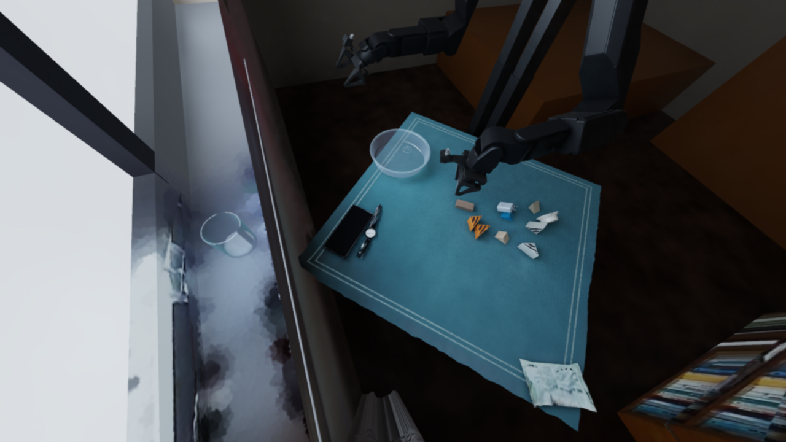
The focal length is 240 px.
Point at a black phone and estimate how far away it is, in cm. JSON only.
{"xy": [344, 240], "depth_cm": 71.5}
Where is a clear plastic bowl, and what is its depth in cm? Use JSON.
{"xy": [408, 147], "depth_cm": 93.2}
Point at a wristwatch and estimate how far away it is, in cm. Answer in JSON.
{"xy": [372, 234], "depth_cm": 73.2}
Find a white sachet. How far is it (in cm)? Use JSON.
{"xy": [564, 380], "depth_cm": 57.1}
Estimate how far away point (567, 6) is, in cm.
70.7
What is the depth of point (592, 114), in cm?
57.0
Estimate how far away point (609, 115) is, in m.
0.568
